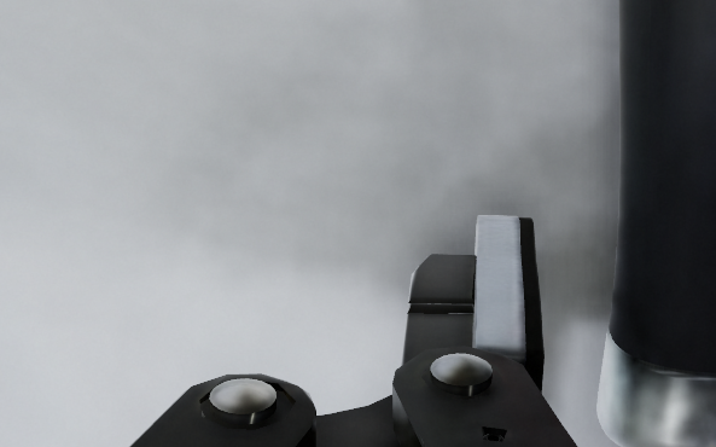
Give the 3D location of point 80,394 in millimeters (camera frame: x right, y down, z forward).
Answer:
(-38, 24, 196)

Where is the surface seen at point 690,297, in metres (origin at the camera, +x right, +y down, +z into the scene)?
(0.037, 0.008, 0.151)

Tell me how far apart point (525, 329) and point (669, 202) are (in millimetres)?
27

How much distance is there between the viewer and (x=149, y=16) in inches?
6.87

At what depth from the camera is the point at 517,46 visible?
171mm

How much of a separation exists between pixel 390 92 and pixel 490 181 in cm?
1.7

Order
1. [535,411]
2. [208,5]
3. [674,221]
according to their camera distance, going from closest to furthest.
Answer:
[535,411]
[674,221]
[208,5]

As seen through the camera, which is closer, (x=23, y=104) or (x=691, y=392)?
(x=691, y=392)

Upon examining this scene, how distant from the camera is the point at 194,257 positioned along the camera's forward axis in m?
0.186

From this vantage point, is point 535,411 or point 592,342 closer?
point 535,411

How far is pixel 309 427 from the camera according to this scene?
0.113 m

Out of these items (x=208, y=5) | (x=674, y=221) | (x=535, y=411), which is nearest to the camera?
(x=535, y=411)

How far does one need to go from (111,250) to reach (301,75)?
0.036 m

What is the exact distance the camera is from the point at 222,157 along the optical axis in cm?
18.1

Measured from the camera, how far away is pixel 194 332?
0.625 ft

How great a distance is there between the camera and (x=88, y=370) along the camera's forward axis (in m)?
0.194

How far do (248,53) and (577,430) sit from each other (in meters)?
0.069

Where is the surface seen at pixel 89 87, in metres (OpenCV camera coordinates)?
(-0.034, -0.017, 0.179)

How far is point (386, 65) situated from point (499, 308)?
1.90 inches

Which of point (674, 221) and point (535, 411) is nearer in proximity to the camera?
point (535, 411)

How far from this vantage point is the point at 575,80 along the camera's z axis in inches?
6.79

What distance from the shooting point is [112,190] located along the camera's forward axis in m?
0.184
